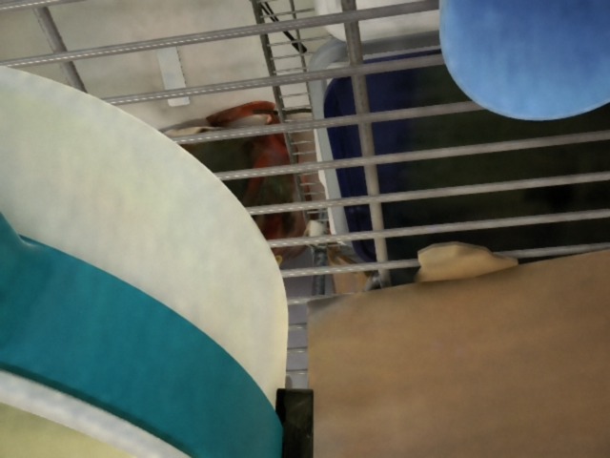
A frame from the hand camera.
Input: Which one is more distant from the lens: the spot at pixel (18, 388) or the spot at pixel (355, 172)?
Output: The spot at pixel (355, 172)
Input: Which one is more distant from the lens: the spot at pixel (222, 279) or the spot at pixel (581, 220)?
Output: The spot at pixel (581, 220)
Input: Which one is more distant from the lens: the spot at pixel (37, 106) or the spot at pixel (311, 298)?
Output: The spot at pixel (311, 298)
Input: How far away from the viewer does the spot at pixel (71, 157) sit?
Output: 95 mm
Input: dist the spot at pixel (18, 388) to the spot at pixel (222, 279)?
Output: 42 mm
